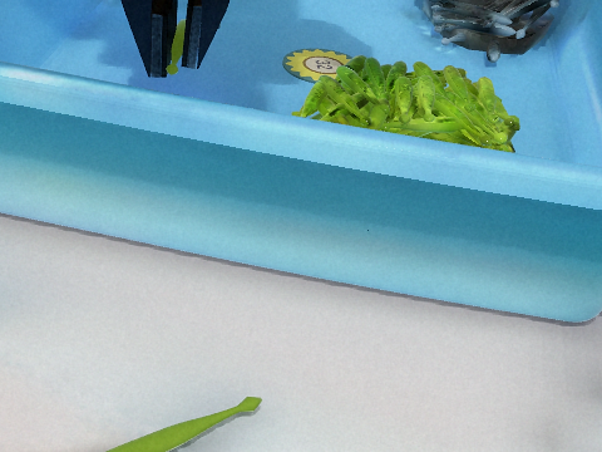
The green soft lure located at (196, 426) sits 196 mm from the camera.
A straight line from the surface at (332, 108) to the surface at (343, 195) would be 69 mm long.
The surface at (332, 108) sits 285 mm from the camera.
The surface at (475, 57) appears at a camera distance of 386 mm.
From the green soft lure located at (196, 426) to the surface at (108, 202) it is 73 mm.
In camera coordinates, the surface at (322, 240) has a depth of 236 mm.
